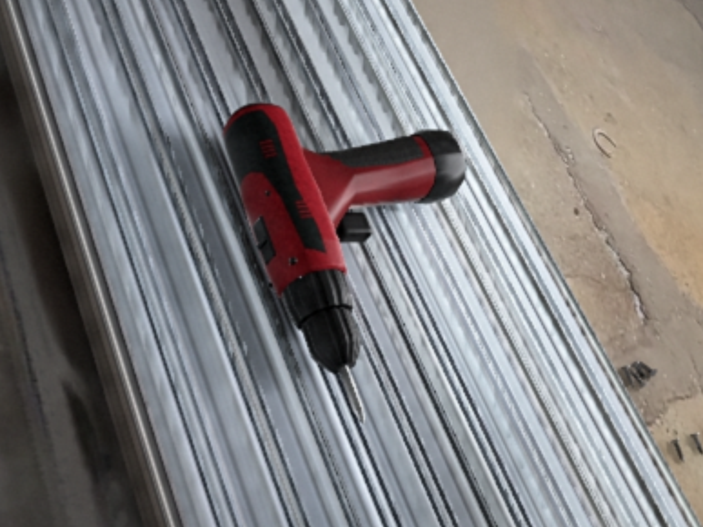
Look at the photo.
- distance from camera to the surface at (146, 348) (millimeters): 380
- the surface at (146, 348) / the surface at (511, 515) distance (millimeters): 238
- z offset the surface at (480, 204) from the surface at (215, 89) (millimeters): 91
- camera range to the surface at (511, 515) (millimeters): 448
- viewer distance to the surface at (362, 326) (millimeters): 466
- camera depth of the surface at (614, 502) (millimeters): 498
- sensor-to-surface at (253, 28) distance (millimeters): 566
